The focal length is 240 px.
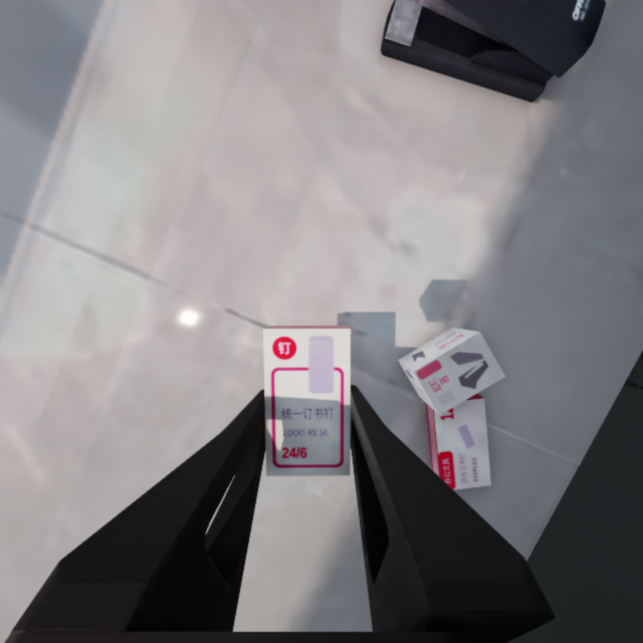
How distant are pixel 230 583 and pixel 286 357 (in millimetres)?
74

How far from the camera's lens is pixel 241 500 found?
0.292 feet

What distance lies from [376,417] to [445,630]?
0.047 m

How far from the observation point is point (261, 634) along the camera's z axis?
35mm

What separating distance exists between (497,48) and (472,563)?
0.853ft

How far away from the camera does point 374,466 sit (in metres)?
0.066

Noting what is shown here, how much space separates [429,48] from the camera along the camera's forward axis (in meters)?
0.164

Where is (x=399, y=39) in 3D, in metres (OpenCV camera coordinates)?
(0.053, -0.192, 0.163)

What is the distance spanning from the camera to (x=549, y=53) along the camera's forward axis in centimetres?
14.6

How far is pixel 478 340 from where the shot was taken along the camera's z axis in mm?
156

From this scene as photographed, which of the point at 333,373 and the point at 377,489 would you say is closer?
the point at 377,489

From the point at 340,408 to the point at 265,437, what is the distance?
3.6cm

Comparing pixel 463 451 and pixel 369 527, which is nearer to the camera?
pixel 369 527

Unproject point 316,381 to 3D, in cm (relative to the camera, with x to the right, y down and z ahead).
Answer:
(-0.2, 2.6, 10.6)

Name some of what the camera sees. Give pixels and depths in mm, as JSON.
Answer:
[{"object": "small white box", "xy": [460, 365], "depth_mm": 157}, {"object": "staple box", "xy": [305, 448], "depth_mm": 108}]

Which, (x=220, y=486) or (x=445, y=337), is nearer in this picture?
(x=220, y=486)

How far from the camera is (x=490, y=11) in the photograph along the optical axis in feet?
0.444

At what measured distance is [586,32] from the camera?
13.7cm
